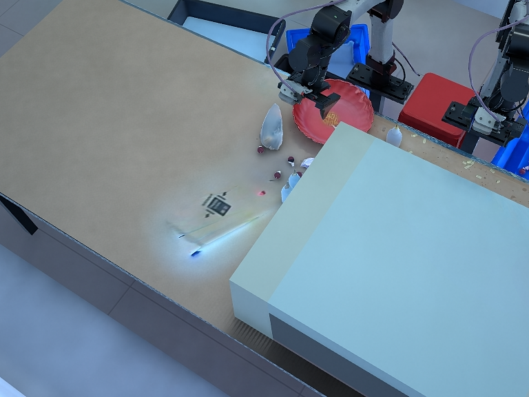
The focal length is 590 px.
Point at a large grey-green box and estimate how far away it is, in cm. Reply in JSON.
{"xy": [398, 307], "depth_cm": 125.9}
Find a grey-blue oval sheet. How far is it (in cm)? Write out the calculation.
Position in the image: (275, 126)
Endpoints: (269, 148), (274, 104)
Size in the image = √((274 - 269)² + (148 - 104)²) = 44 px
Real size ≈ 14.2 cm
Depth = focal length · real size / size in the image = 590 · 14.2 / 44 = 190.4 cm
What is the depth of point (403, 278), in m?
1.29
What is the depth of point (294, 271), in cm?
130.9
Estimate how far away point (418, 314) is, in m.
1.25
